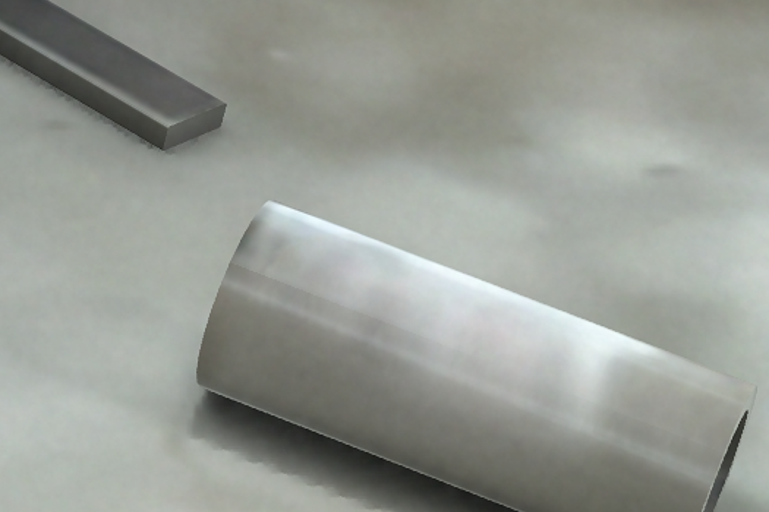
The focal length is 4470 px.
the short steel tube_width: 3.1 cm.
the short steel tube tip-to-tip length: 8.4 cm.
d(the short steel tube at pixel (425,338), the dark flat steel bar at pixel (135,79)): 11.9 cm.
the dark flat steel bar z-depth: 78.5 cm.
